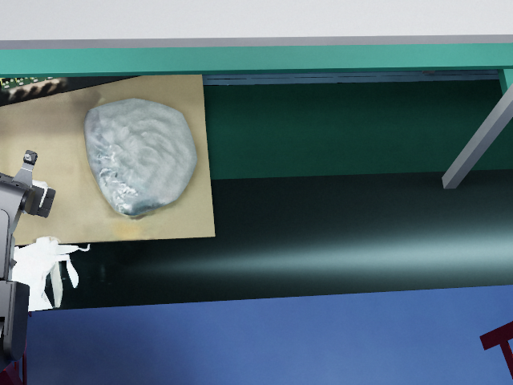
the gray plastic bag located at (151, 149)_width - 0.3 meters.
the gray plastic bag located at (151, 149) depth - 2.4 meters.
